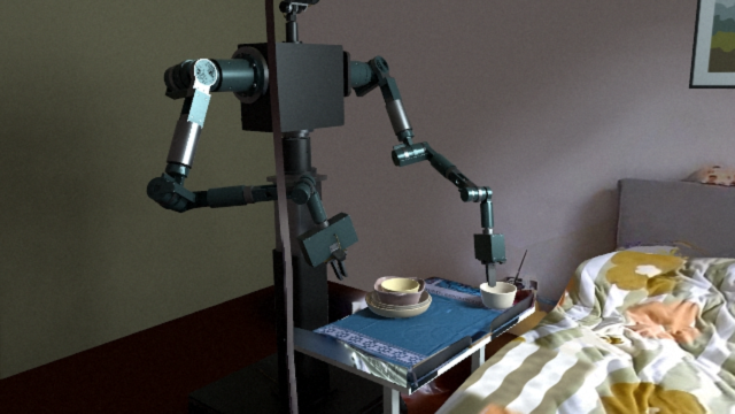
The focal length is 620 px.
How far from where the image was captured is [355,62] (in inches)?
85.78

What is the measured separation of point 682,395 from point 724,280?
82.0cm

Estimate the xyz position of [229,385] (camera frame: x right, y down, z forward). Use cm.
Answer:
(-51.4, 66.3, 228.4)

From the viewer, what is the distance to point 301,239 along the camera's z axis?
162.2 cm

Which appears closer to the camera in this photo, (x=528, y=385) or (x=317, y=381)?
(x=528, y=385)

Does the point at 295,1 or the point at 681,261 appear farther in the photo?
the point at 681,261

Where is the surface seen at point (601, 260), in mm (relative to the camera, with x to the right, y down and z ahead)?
(966, 221, 2543)

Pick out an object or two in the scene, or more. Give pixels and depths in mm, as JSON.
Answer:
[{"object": "white bowl", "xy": [502, 300], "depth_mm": 1867}, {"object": "cream yellow bowl", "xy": [409, 288], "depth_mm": 1930}]

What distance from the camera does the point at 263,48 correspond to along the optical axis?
183.3cm

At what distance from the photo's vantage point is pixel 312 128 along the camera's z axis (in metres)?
1.98

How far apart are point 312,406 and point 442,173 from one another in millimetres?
921

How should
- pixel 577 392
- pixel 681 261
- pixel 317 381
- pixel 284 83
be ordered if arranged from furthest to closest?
1. pixel 681 261
2. pixel 317 381
3. pixel 284 83
4. pixel 577 392

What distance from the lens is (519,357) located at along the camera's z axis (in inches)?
75.68

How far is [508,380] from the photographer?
5.857 feet

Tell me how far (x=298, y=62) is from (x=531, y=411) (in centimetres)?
121.0

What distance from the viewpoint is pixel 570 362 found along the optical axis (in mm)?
1893

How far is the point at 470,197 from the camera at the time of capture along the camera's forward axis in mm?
1917

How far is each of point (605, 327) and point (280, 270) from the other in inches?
45.97
